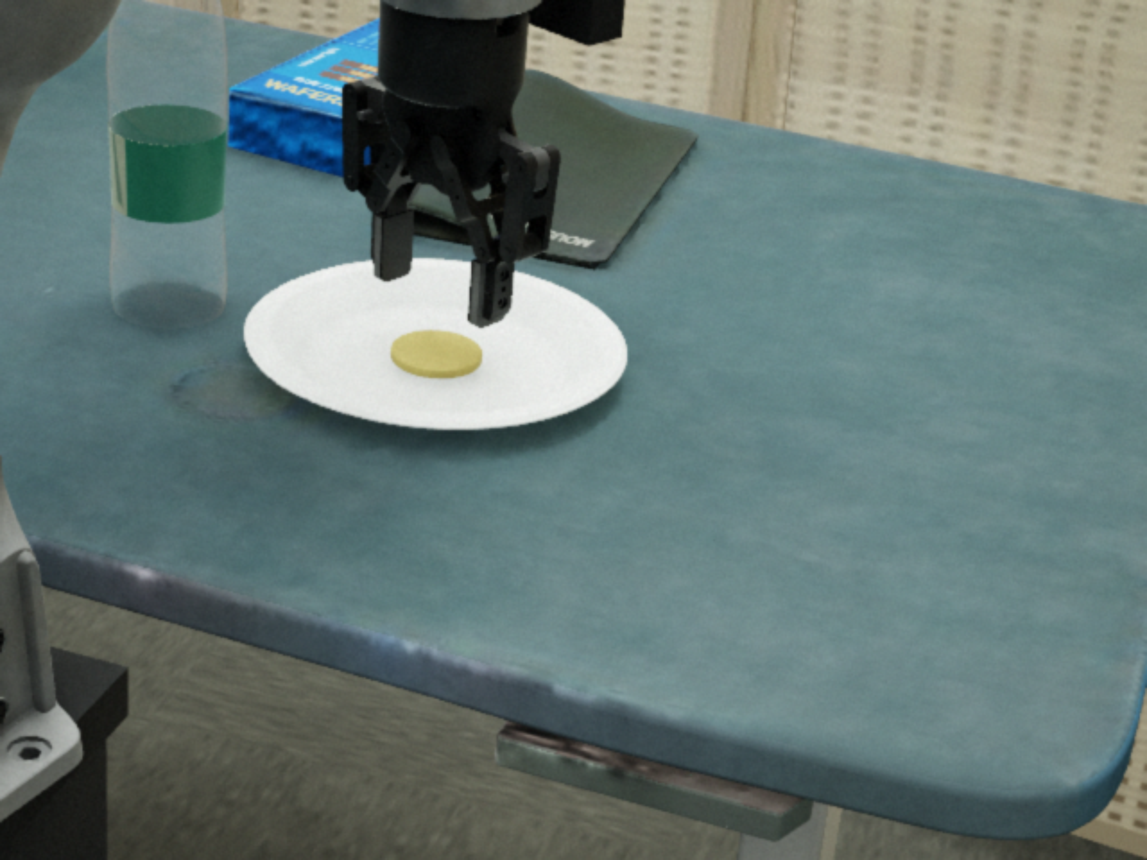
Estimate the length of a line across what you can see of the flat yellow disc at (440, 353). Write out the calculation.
Physical size ≈ 4.9 cm
Edges: (390, 353), (482, 353)
Size in the image = 482 - 390 = 92 px
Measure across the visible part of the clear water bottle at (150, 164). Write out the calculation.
Physical size ≈ 6.0 cm
Edges: (109, 164), (225, 164)
Size in the image = 225 - 109 = 116 px
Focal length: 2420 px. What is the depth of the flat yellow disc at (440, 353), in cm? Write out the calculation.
Distance = focal length · physical size / size in the image = 2420 · 4.9 / 92 = 128.9 cm
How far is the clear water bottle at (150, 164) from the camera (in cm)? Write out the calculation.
Distance = focal length · physical size / size in the image = 2420 · 6.0 / 116 = 125.2 cm
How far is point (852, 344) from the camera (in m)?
1.36
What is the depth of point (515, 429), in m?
1.24
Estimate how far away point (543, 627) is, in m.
1.07
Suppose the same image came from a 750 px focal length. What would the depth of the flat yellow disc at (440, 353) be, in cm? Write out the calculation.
Distance = focal length · physical size / size in the image = 750 · 4.9 / 92 = 39.9 cm
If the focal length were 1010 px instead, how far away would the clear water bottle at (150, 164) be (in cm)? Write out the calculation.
Distance = focal length · physical size / size in the image = 1010 · 6.0 / 116 = 52.2 cm
